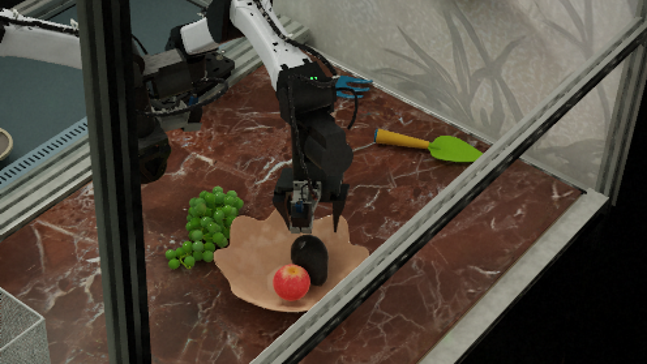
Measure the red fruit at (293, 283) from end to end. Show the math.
True size ≈ 6.0 cm
Edges: (272, 283), (310, 283)
Size in the image = 310 - 272 = 38 px
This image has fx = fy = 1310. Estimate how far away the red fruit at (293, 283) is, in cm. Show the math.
Depth = focal length · true size / size in the image = 1310 · 6.0 / 38 = 206.8 cm
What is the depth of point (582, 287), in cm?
260.4
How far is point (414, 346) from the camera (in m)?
2.106
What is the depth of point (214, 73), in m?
2.570
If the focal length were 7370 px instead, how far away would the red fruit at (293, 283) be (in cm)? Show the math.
Depth = focal length · true size / size in the image = 7370 · 6.0 / 38 = 1163.7 cm
